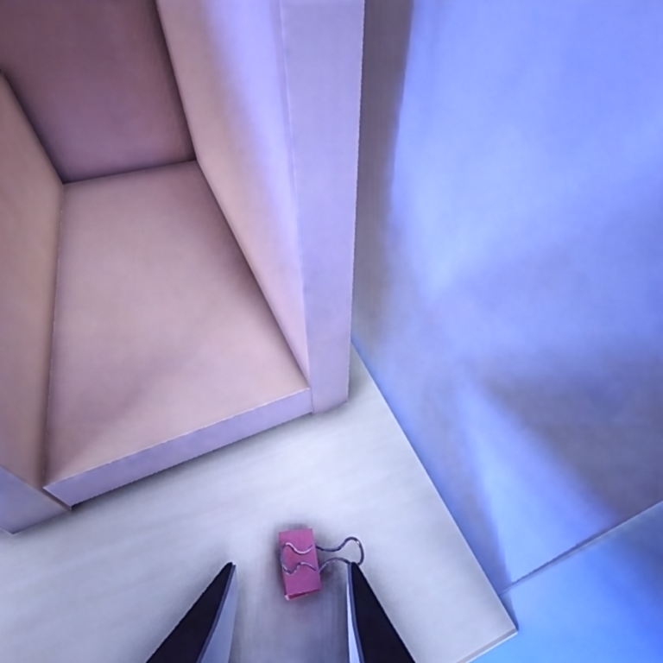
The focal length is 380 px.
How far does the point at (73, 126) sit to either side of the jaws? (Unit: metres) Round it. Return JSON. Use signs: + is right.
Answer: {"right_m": -0.13}
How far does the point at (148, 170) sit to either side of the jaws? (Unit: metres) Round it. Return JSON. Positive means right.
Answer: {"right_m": -0.10}
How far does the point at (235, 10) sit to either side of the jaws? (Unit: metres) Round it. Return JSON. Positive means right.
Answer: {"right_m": -0.01}
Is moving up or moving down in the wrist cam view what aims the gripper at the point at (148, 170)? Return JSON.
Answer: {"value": "up"}
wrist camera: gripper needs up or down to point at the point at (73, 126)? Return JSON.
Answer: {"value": "up"}
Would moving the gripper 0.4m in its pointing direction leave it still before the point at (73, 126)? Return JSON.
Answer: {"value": false}
